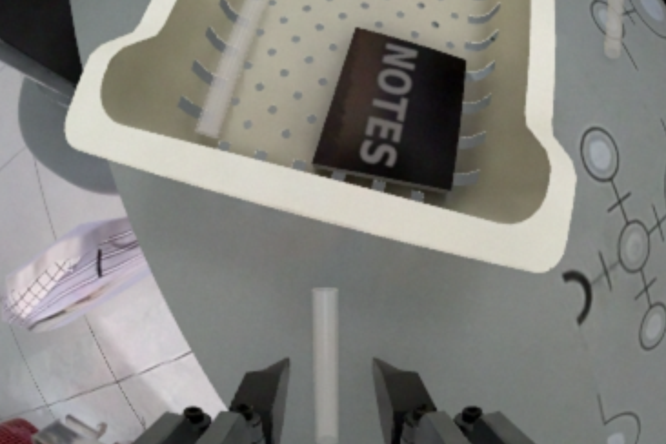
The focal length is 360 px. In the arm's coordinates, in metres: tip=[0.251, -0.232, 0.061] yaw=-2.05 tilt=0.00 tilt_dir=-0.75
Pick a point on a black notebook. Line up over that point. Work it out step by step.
Black notebook: pixel (384, 122)
Where the gripper would land: (331, 351)
Error right in the image ≈ 0.026 m
Error up in the image ≈ 0.113 m
Image right, in the arm's axes = (cos(yaw), sin(yaw)) = (cos(-2.05), sin(-2.05)) = (-0.461, -0.887)
Image up, in the arm's axes = (-sin(yaw), cos(yaw)) = (0.887, -0.461)
Move = error right × image right + error up × image up = 0.026 × (-0.461, -0.887) + 0.113 × (0.887, -0.461) = (0.088, -0.075) m
New position = tip + move = (0.251, -0.232) + (0.088, -0.075) = (0.339, -0.307) m
Length of the move = √(0.088² + (-0.075)²) = 0.116 m
Lined up before moving (within 0.02 m)? 0.116 ≥ 0.02, so no
